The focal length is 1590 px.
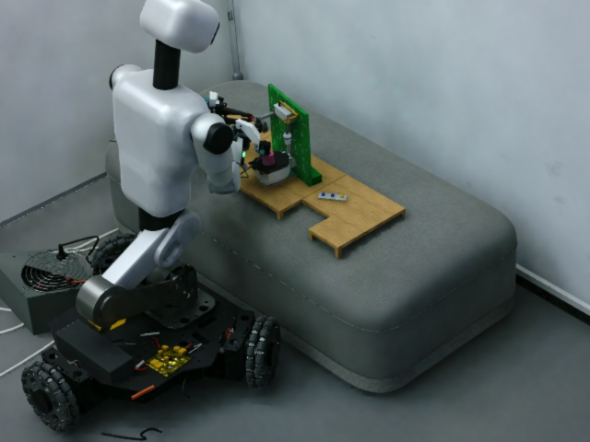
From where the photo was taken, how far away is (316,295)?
413.0cm

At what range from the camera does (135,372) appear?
411.4 centimetres

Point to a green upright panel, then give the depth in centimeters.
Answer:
(299, 163), 433.6 centimeters

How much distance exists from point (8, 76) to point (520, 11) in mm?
1488

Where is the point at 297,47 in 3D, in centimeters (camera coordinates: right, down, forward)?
(0.7, -53.5, 489.6)

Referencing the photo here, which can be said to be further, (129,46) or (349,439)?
(129,46)

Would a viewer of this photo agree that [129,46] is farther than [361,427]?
Yes

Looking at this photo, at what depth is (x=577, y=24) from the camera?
3933 millimetres

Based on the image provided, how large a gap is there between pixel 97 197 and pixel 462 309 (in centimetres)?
135.5

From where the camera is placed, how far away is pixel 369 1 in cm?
452.7

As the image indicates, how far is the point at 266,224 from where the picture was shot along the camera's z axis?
427.7cm

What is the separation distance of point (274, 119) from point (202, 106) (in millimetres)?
480

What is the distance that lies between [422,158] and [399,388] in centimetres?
78.6

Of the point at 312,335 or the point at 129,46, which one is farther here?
the point at 129,46

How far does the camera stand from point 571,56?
13.118ft

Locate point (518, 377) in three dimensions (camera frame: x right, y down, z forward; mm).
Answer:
(593, 415, 4220)

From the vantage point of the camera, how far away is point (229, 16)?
5.029 m

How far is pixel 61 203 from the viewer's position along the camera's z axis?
4.987m
